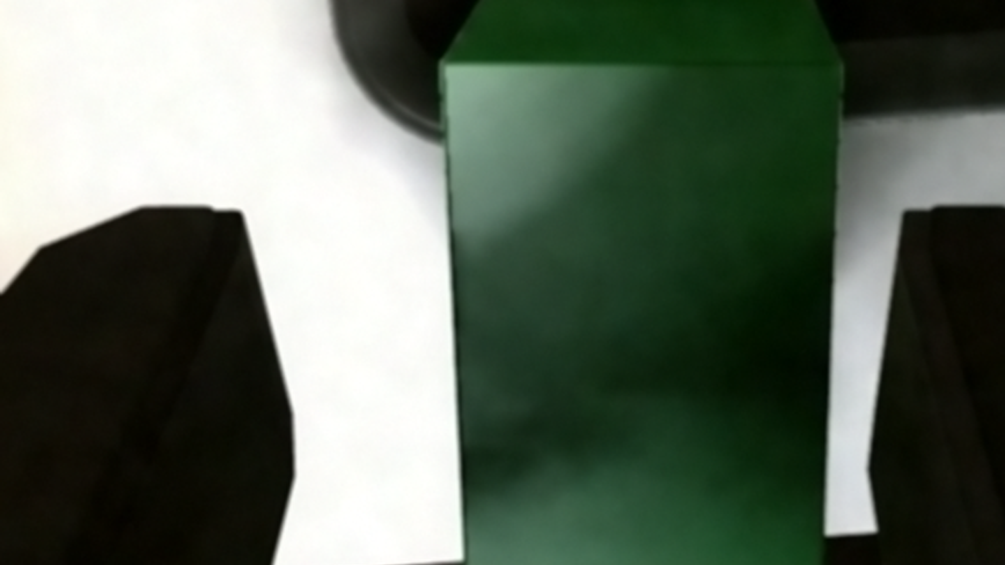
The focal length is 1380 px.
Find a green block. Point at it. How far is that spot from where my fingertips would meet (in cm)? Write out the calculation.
Where the fingertips would meet: pixel (582, 311), depth ≈ 9.6 cm
Green block: pixel (630, 104), depth ≈ 8.8 cm
Ahead = object depth − fingertip depth = 8.8 − 9.6 = -0.8 cm
Right of the fingertips ≈ 0.4 cm
Down from the fingertips ≈ -1.4 cm
Total distance = √(ahead² + right² + down²) = √((-0.8)² + 0.4² + (-1.4)²) = 1.7 cm
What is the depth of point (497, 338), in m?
0.09
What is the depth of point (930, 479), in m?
0.08
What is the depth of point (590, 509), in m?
0.10
